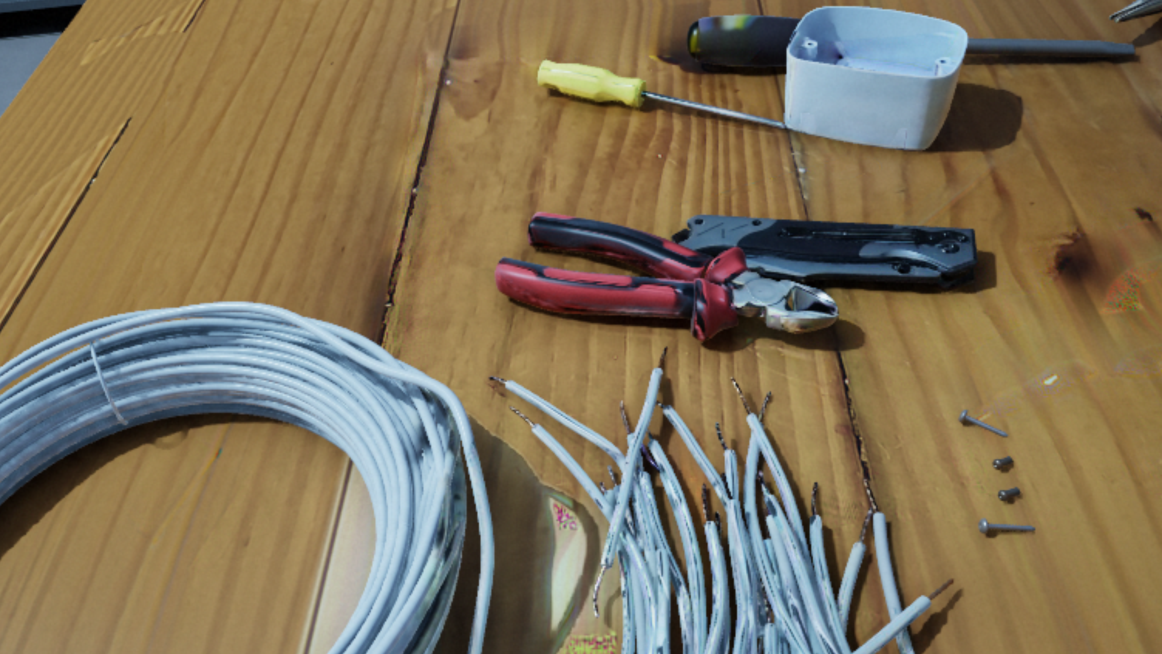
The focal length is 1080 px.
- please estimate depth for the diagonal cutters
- Roughly 47.6 centimeters.
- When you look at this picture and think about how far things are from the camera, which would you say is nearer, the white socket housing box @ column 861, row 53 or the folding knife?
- The folding knife.
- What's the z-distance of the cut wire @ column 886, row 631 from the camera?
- Roughly 35.1 centimeters.
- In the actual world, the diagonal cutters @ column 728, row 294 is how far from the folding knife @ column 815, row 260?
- Roughly 5.2 centimeters.
